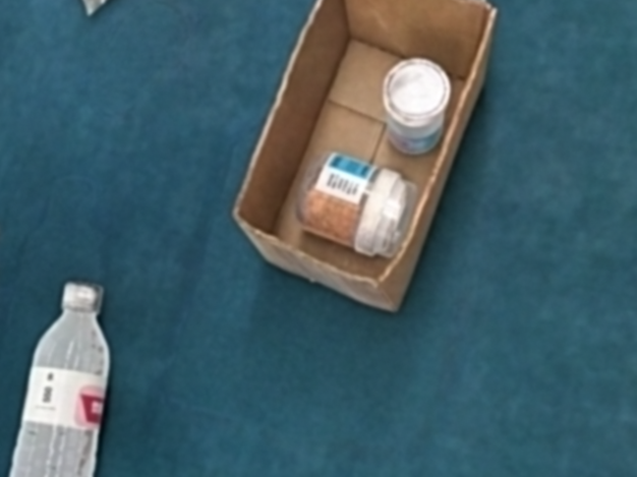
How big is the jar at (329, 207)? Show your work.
Real size ≈ 6.8 cm
Edge pixels: (320, 235), (348, 157)
Size in the image = √((348 − 320)² + (235 − 157)²) = 83 px
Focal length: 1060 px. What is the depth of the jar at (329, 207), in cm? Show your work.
Distance from the camera = focal length × real size / size in the image = 1060 × 6.8 / 83 = 86.8 cm
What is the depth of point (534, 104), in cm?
92.2
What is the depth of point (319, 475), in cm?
84.1
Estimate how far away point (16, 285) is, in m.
0.94
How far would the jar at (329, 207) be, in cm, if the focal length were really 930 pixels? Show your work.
Distance from the camera = focal length × real size / size in the image = 930 × 6.8 / 83 = 76.2 cm
